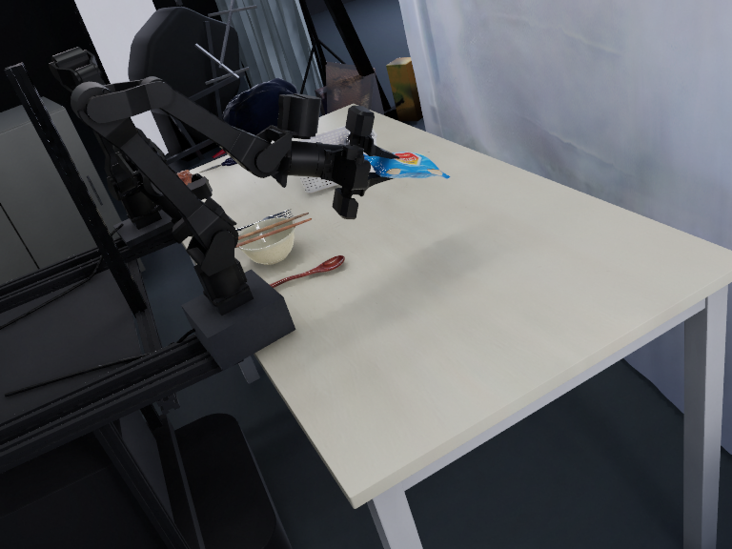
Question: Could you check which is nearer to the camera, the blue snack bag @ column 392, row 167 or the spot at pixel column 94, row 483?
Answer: the blue snack bag @ column 392, row 167

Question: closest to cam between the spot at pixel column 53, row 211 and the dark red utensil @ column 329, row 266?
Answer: the dark red utensil @ column 329, row 266

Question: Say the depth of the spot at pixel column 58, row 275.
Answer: ~1.56 m

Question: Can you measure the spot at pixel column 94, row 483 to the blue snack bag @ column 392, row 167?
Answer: ~0.85 m

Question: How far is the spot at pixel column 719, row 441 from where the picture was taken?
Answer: ~1.21 m

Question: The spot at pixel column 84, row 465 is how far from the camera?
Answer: ~1.32 m

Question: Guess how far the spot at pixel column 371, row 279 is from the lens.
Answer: ~1.22 m

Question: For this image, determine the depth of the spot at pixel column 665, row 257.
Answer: ~1.05 m

